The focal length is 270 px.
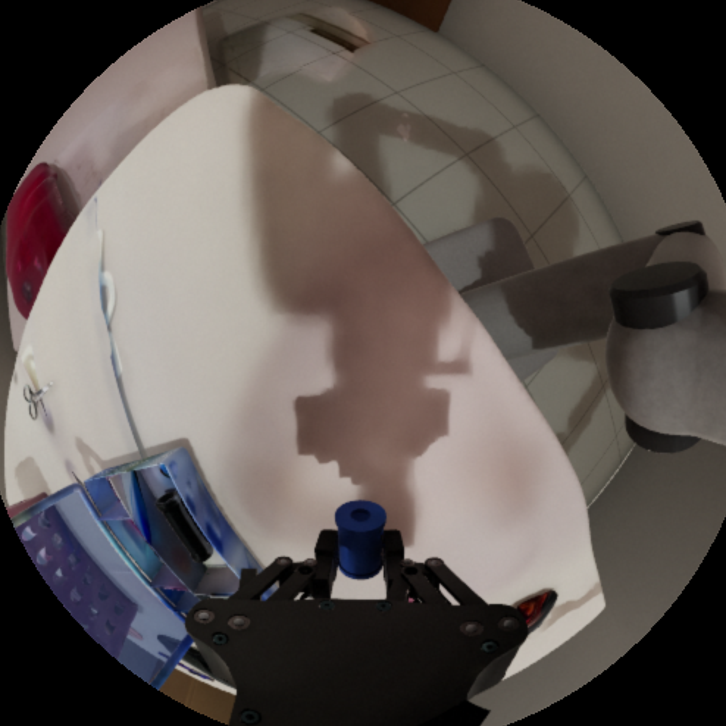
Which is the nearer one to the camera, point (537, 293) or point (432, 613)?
point (432, 613)

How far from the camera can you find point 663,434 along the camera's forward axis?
0.118 m

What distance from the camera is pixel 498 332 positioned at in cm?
47.7

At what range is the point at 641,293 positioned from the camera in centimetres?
11.4

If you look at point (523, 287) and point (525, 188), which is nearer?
point (523, 287)

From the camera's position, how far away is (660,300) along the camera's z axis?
0.099 meters

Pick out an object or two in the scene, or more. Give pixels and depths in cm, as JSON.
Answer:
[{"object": "thread spool", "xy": [362, 562], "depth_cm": 9.5}]

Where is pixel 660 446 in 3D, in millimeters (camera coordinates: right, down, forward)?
(259, 74, 122)

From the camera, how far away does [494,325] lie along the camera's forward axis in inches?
18.86

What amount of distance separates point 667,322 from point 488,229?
634mm

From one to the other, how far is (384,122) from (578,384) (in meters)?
1.501

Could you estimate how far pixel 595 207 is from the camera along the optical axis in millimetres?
931

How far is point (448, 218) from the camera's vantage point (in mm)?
885

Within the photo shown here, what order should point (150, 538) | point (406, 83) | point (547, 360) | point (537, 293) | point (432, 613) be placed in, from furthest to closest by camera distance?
1. point (406, 83)
2. point (547, 360)
3. point (537, 293)
4. point (150, 538)
5. point (432, 613)

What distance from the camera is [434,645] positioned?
0.037 metres

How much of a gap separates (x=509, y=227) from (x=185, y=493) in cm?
86.3

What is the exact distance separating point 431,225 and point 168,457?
1014 mm

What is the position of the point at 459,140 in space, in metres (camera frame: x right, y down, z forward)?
(0.416, -0.971, 0.838)
